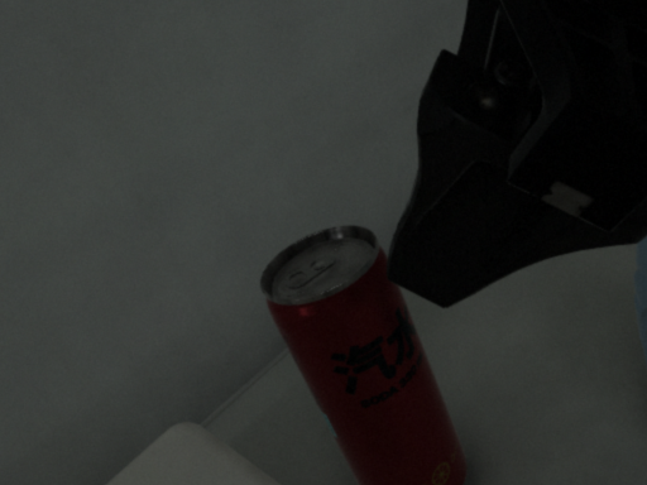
Prompt: Which object has the greater depth, point x=175, y=78 or point x=372, y=62?
Response: point x=372, y=62

Prompt: Which object has the greater depth, the red soda can located at x=350, y=380 or point x=46, y=411?
Response: point x=46, y=411

Prompt: Which object has the greater depth, point x=437, y=456 or point x=247, y=275?
Response: point x=247, y=275

Prompt: Which object has the greater depth, point x=348, y=201 or point x=595, y=153?
Response: point x=348, y=201

Prompt: Please determine how far apart the red soda can located at x=350, y=380 and point x=595, y=153 are. I need it in m. Number only.
Response: 0.185

